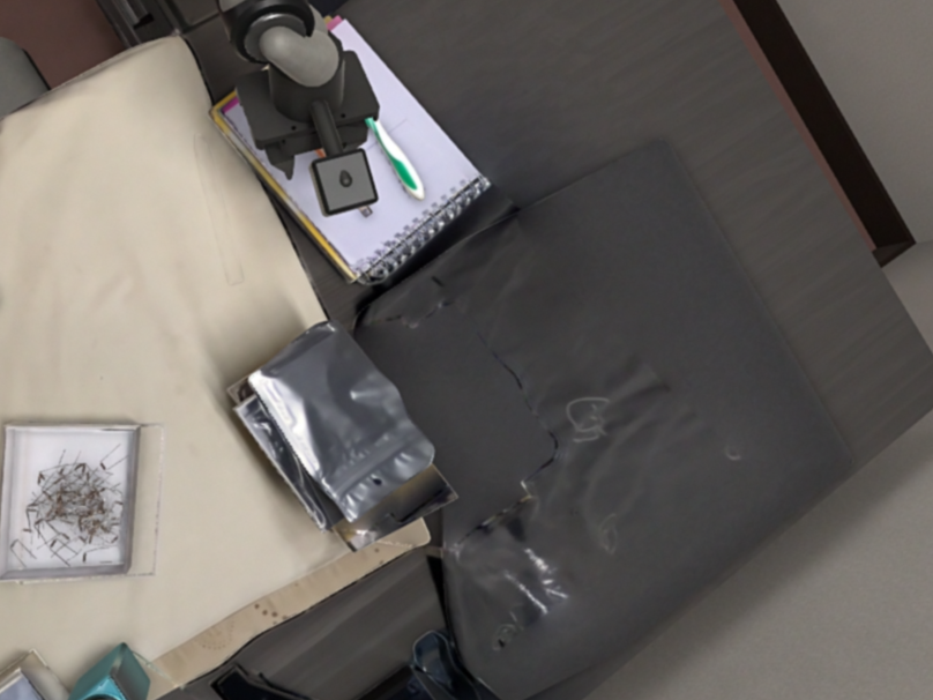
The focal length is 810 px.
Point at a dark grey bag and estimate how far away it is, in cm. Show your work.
Location: (574, 340)
Edges: (468, 238), (681, 601)
Size in the image = √((681 − 468)² + (601 − 238)²) = 421 px
Real size ≈ 42.8 cm
Depth = focal length × real size / size in the image = 810 × 42.8 / 421 = 82.3 cm
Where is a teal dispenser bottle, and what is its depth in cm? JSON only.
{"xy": [111, 675], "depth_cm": 64.8}
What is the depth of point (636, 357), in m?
0.830
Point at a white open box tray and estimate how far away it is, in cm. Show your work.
Location: (97, 440)
Edges: (63, 577), (71, 423)
Size in the image = √((71 − 63)² + (577 − 423)²) = 154 px
Real size ≈ 13.2 cm
Depth = focal length × real size / size in the image = 810 × 13.2 / 154 = 69.4 cm
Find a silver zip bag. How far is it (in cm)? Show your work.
Location: (360, 429)
Edges: (287, 345), (395, 490)
Size in the image = √((395 − 287)² + (490 − 345)²) = 181 px
Real size ≈ 14.8 cm
Depth = focal length × real size / size in the image = 810 × 14.8 / 181 = 66.2 cm
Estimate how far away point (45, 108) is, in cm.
75.7
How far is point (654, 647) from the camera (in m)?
0.915
